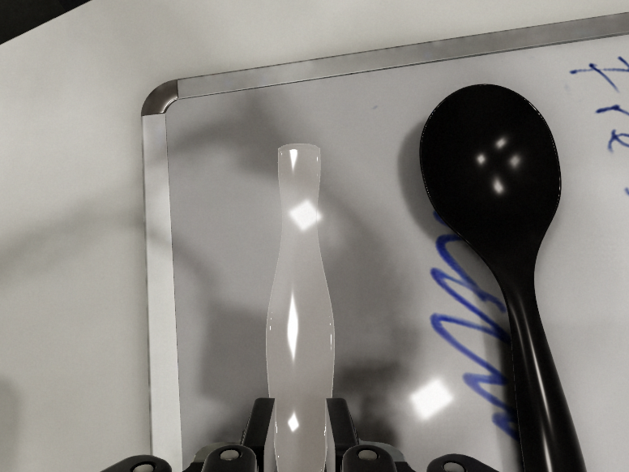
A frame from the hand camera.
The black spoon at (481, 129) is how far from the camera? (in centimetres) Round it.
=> 19 centimetres
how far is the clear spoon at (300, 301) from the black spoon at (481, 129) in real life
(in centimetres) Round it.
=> 11 centimetres
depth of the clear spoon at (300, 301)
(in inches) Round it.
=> 6 inches
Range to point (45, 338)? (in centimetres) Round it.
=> 19 centimetres
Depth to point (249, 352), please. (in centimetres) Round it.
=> 17 centimetres
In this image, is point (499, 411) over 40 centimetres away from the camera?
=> no
